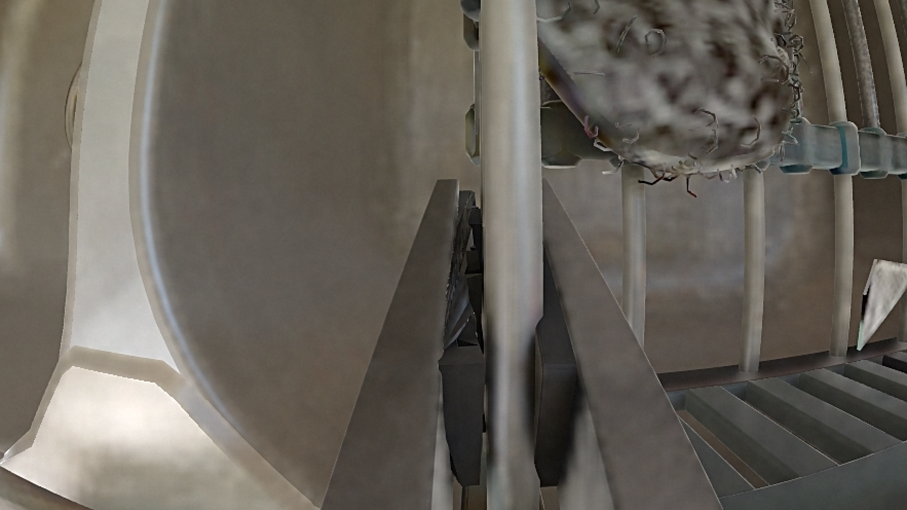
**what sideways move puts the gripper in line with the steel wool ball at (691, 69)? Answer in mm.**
40 mm right

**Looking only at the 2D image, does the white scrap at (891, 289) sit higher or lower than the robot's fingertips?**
lower

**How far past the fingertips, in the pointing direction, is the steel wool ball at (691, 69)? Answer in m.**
around 0.011 m

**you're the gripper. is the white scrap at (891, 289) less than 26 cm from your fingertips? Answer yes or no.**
yes

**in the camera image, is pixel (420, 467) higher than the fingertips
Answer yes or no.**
no

